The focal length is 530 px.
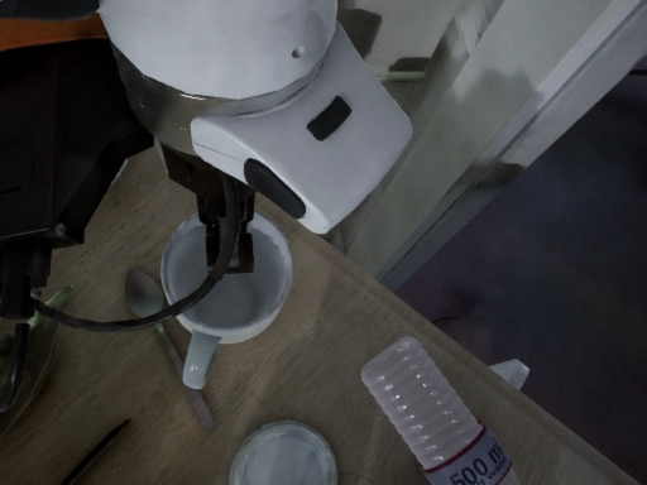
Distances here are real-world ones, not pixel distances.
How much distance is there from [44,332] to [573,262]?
1.541 m

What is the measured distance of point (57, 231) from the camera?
0.671ft

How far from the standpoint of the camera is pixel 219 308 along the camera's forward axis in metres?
0.469

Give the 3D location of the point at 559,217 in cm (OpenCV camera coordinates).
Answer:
(73.4, -7.7, 165.2)

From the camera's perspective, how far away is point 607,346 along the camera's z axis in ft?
4.989

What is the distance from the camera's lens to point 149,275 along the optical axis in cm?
47.3

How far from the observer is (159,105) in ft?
0.655

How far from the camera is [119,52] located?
0.190 m

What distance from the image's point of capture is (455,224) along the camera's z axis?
0.783 metres

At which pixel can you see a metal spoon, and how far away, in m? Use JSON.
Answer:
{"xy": [138, 297], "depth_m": 0.464}

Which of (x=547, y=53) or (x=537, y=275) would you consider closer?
(x=547, y=53)

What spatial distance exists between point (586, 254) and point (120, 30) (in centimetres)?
169.0

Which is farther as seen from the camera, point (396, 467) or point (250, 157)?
point (396, 467)

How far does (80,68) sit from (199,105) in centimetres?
7.7

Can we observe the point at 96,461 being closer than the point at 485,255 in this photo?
Yes

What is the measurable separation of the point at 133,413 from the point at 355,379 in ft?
0.622

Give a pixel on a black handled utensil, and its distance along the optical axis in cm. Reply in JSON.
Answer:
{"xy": [106, 441], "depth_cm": 39.7}

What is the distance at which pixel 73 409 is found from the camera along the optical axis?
0.426m

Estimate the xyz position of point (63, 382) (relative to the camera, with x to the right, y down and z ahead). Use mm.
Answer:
(-211, 114, 431)
